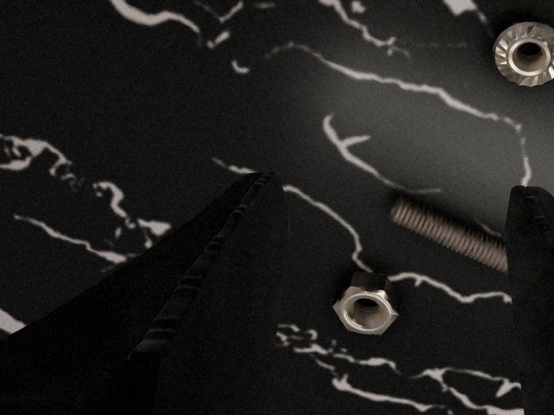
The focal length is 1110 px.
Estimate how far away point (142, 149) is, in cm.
23.0
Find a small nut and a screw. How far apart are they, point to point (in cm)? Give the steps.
Small nut: at (377, 320), depth ≈ 23.7 cm
Screw: at (434, 227), depth ≈ 22.3 cm
Difference in the image plane ≈ 2.5 cm
Depth difference = 23.7 - 22.3 = 1.4 cm
Distance = √(difference in the image plane² + depth difference²) = √(2.5² + 1.4²) = 2.9 cm
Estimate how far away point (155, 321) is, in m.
0.091
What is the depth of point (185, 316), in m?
0.093
